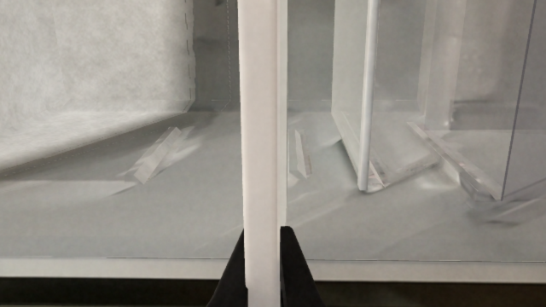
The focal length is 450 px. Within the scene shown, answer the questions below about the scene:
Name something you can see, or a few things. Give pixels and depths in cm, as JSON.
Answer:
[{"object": "white strip", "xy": [265, 131], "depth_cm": 9.0}, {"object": "clear panel", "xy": [364, 23], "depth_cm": 40.5}]

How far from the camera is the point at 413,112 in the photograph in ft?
2.30

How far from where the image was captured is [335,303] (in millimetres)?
331

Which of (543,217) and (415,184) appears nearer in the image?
(543,217)

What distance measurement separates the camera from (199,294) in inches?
13.07

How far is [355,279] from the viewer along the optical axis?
1.064 feet

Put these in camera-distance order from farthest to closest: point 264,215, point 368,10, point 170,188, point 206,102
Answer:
1. point 206,102
2. point 170,188
3. point 368,10
4. point 264,215

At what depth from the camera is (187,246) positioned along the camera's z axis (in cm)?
33.2

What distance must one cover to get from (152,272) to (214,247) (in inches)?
1.90

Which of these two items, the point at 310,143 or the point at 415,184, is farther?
the point at 310,143

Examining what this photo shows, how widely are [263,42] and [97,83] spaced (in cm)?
70.1

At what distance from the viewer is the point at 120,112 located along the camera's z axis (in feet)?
2.33

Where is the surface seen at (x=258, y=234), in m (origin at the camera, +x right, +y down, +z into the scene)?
(-0.003, 0.017, 0.097)

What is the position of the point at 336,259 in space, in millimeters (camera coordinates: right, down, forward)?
(45, 76, 320)

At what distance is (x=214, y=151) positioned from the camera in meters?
0.53

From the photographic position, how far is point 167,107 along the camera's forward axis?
71.6 cm

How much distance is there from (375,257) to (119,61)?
546mm

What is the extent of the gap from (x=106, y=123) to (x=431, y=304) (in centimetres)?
50.5
